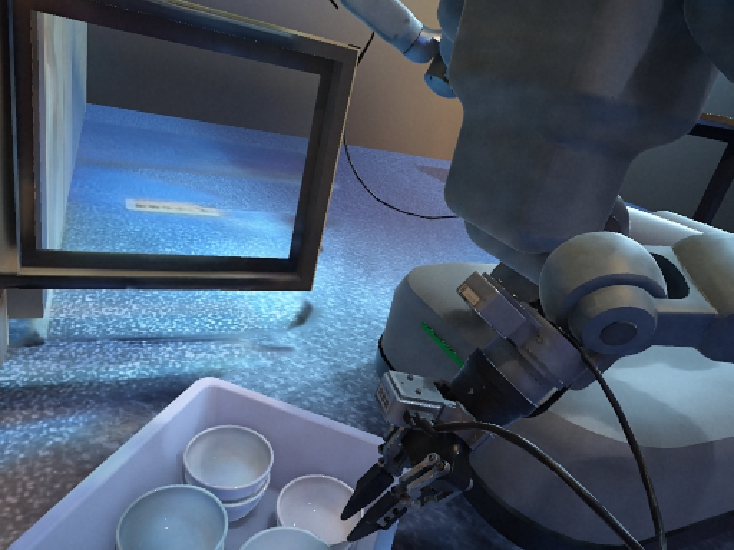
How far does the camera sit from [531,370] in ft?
1.312

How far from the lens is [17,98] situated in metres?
0.647

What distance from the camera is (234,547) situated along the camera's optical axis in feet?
2.043

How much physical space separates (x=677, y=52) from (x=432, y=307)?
0.479 metres

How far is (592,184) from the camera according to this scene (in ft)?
1.996

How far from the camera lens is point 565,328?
0.410 metres

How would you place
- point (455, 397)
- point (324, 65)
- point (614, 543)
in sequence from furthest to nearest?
point (324, 65) → point (614, 543) → point (455, 397)

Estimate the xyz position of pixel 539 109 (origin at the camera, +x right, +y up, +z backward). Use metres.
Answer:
(0.195, 0.187, -0.571)

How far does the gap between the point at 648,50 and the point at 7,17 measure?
701 millimetres

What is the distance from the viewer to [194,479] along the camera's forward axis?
1.984 ft

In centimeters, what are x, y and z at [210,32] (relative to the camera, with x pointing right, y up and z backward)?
(-21.9, 33.9, -70.7)

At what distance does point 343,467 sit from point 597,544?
0.337 metres

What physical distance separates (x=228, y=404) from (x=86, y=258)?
0.314 metres

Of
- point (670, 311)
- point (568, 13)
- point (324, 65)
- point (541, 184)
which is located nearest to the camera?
point (670, 311)

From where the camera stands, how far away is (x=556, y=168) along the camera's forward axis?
58.3 centimetres

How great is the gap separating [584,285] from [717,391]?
1.697ft

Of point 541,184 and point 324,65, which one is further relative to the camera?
point 324,65

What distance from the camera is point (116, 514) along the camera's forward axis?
0.553 meters

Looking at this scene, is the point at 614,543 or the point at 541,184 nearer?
the point at 541,184

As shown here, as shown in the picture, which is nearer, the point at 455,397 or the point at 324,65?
the point at 455,397

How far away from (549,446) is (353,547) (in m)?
0.285

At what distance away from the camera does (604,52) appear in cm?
49.8

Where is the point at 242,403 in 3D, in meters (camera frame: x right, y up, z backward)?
(-0.173, -0.179, -0.705)
